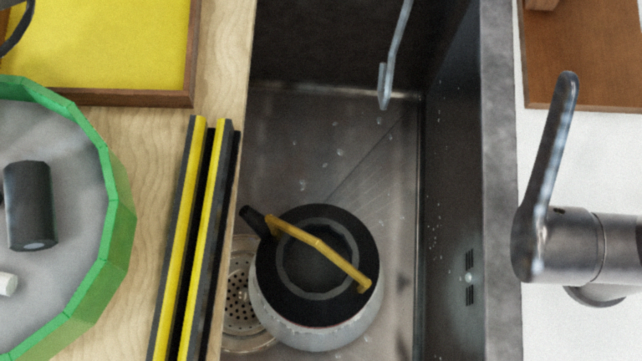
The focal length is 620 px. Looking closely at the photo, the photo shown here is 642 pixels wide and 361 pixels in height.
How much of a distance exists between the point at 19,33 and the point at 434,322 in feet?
1.299

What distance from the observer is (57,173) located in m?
0.347

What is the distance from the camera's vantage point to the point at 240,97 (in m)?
0.416

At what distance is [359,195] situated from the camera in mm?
630

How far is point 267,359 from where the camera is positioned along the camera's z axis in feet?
1.903

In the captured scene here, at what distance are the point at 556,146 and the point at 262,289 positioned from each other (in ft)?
0.882

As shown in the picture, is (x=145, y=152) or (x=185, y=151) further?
(x=145, y=152)

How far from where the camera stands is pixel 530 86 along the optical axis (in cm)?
43.0

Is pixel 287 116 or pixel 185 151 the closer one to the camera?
pixel 185 151

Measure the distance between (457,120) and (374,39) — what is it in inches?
4.74

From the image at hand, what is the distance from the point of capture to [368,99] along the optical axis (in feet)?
2.171

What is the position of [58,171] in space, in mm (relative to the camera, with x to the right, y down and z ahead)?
(-148, -5, 347)

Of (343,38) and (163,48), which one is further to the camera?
(343,38)

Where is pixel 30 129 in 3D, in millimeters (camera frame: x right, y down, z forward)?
(-166, -29, 354)

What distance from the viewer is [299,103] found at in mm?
658

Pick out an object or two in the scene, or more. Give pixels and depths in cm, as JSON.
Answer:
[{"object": "hook", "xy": [406, 11], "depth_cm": 37.0}, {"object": "faucet handle", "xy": [537, 241], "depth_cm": 31.4}, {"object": "black cylinder", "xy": [22, 216], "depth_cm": 31.7}, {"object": "kettle", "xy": [314, 241], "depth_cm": 41.5}]

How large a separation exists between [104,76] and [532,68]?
0.293 meters

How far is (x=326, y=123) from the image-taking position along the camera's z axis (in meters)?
0.652
